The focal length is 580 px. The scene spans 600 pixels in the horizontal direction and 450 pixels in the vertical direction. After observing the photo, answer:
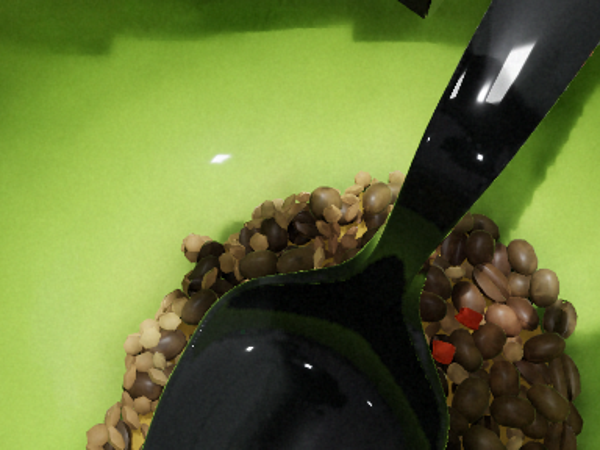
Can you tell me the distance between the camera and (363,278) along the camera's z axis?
117 mm

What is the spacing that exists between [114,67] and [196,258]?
2.06 inches

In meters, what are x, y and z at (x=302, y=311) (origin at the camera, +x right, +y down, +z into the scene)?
(0.001, 0.019, 0.132)

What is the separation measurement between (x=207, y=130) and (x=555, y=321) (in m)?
0.106

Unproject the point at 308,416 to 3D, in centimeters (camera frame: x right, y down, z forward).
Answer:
(0.2, 4.3, 13.0)

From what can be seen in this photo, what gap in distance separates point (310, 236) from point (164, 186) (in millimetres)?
41

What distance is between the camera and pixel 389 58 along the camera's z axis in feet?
0.529

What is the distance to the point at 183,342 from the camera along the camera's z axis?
14.9 centimetres

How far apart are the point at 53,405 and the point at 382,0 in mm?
126

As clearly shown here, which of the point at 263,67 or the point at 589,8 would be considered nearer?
the point at 589,8

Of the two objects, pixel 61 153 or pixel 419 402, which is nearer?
pixel 419 402

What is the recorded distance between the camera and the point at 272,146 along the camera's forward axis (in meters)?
0.169

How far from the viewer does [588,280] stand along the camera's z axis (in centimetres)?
14.9

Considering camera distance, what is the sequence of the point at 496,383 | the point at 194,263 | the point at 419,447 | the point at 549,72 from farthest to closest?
the point at 194,263
the point at 496,383
the point at 419,447
the point at 549,72

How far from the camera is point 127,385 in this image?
0.464 ft

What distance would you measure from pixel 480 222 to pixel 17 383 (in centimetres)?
12.0

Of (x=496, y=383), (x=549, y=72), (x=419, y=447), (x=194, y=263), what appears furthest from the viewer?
(x=194, y=263)

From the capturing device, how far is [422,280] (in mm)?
112

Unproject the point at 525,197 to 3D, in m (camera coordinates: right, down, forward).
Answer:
(0.063, -0.008, 0.159)

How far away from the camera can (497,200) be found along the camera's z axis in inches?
6.42

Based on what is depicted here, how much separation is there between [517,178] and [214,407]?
0.100 meters

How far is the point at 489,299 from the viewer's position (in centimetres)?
15.3

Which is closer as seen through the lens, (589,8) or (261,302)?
(589,8)
